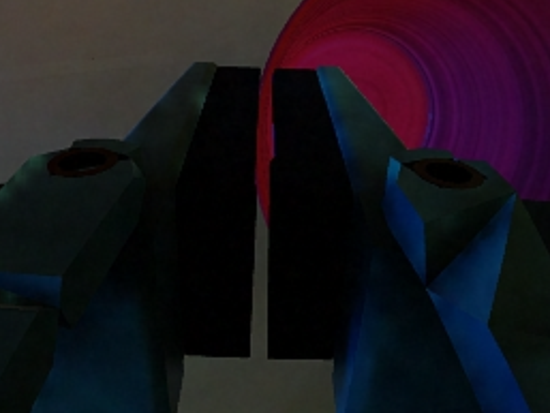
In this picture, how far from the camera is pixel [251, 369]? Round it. 9 inches
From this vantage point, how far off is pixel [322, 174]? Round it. 2 inches
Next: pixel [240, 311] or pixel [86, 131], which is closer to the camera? pixel [240, 311]
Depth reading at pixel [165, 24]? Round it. 7 inches
